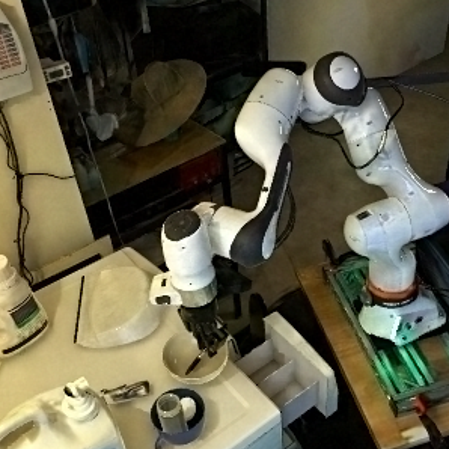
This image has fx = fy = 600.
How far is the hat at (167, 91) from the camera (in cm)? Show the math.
Actual size ≈ 37.6 cm
Opposite edges: (122, 142), (194, 62)
Apparent size = √((194 - 122)² + (142 - 62)²) = 108 px
Depth = focal length × actual size / apparent size = 600 × 37.6 / 108 = 208.9 cm
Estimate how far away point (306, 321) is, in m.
2.787
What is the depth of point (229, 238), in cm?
111.5
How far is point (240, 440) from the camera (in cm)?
119.6
